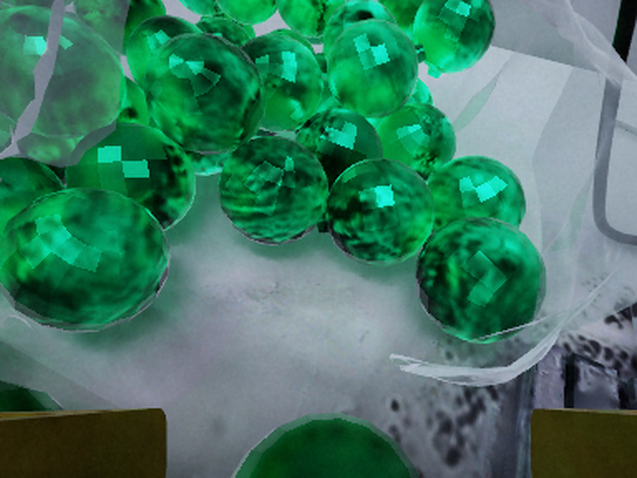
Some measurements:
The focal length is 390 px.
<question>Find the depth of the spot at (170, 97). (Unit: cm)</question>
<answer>15.8 centimeters</answer>
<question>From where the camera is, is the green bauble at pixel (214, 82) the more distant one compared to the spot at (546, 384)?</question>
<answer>yes</answer>
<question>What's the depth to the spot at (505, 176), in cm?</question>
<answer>17.0 centimeters</answer>
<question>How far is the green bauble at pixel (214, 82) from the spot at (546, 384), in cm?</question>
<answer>16.7 centimeters</answer>
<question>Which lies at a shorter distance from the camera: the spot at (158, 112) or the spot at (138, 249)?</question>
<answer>the spot at (138, 249)</answer>
